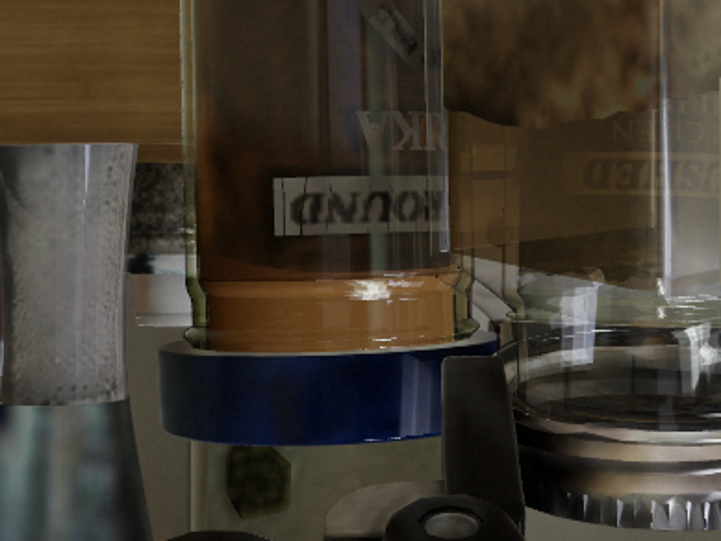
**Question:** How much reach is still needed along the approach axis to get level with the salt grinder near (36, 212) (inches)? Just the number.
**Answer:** 11.5

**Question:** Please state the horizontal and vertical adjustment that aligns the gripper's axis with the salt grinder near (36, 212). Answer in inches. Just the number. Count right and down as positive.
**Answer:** (-5.9, 2.5)

